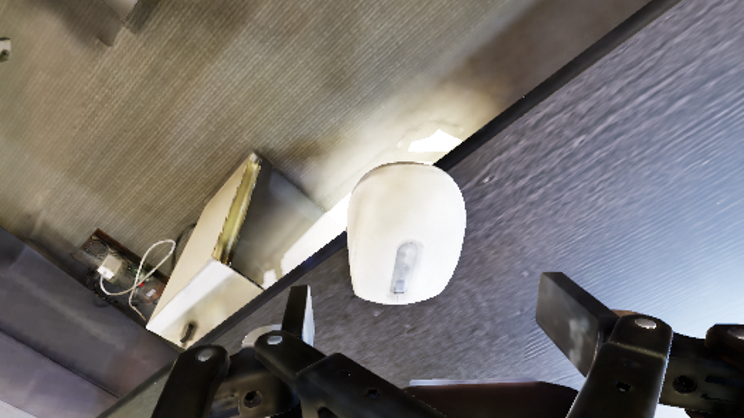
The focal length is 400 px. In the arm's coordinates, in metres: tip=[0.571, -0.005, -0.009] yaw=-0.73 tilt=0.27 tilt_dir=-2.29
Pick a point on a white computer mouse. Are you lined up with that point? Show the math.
White computer mouse: pixel (401, 206)
Spot straight below the gripper: (402, 236)
Error right in the image ≈ -0.001 m
Error up in the image ≈ 0.015 m
Image right, in the arm's axes = (cos(yaw), sin(yaw)) = (cos(-0.73), sin(-0.73)) = (0.745, -0.667)
Image up, in the arm's axes = (-sin(yaw), cos(yaw)) = (0.667, 0.745)
Move = error right * image right + error up * image up = -0.001 * (0.745, -0.667) + 0.015 * (0.667, 0.745) = (0.009, 0.012) m
Goal = tip + move = (0.571, -0.005) + (0.009, 0.012) = (0.580, 0.007) m
Length of the move = sqrt(0.009^2 + 0.012^2) = 0.015 m
Lined up (within 0.02 m)? 0.015 < 0.02, so yes
